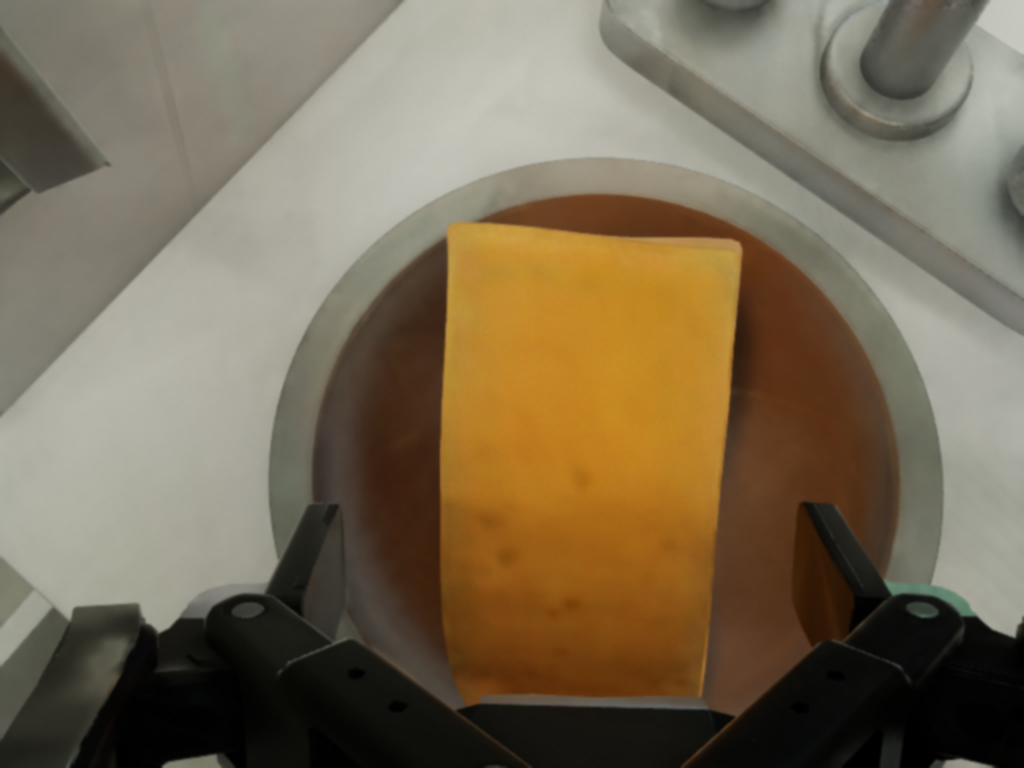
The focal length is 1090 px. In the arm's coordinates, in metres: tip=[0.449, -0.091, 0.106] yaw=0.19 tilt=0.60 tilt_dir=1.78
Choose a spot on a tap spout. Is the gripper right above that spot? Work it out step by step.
Tap spout: pixel (896, 70)
Spot straight below the gripper: (554, 571)
Gap right in the image ≈ 0.081 m
Gap up in the image ≈ 0.109 m
Image right, in the arm's axes = (cos(yaw), sin(yaw)) = (cos(0.19), sin(0.19)) = (0.982, 0.189)
Image up, in the arm's axes = (-sin(yaw), cos(yaw)) = (-0.189, 0.982)
Move = gap right × image right + gap up × image up = 0.081 × (0.982, 0.189) + 0.109 × (-0.189, 0.982) = (0.059, 0.122) m
Goal = tip + move = (0.449, -0.091) + (0.059, 0.122) = (0.508, 0.031) m
Length of the move = √(0.059² + 0.122²) = 0.136 m
Lined up (within 0.02 m)? 0.136 ≥ 0.02, so no
